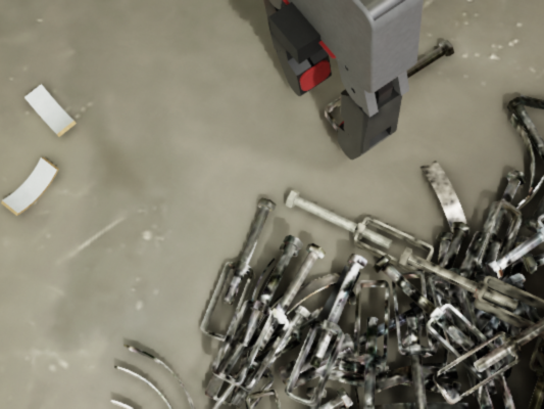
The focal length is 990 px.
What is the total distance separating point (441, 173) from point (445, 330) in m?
0.17

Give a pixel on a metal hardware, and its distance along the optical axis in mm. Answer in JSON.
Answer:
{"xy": [292, 201], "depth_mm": 972}

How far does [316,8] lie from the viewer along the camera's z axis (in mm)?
765

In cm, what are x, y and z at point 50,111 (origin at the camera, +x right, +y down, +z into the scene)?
(-23.4, -9.7, 104.5)

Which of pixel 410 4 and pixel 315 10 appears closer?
pixel 410 4

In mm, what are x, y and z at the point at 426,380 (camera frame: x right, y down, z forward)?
(139, 159, 897)

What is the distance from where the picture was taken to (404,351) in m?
0.88

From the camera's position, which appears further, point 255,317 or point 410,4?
point 255,317

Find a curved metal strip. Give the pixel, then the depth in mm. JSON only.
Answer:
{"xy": [431, 170], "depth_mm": 978}

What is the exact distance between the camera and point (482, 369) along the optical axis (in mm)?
842

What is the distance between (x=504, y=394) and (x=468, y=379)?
33mm

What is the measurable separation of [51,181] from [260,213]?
221 millimetres

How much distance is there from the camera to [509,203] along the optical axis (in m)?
0.93

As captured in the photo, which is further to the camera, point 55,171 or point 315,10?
point 55,171

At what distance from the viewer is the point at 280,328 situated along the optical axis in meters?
0.92

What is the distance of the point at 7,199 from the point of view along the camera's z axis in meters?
1.00

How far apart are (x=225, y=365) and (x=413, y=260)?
197mm

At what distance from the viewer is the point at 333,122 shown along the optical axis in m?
1.00

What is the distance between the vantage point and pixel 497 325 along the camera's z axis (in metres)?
0.92
